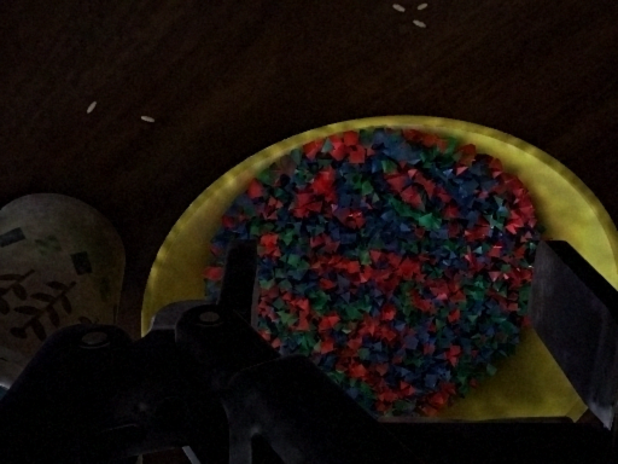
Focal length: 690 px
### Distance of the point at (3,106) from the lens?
roughly 0.277 m

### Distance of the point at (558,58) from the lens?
roughly 0.274 m

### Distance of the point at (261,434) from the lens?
roughly 0.092 m

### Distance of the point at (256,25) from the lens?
roughly 0.264 m

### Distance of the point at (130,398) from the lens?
roughly 0.113 m

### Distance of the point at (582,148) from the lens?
roughly 0.294 m

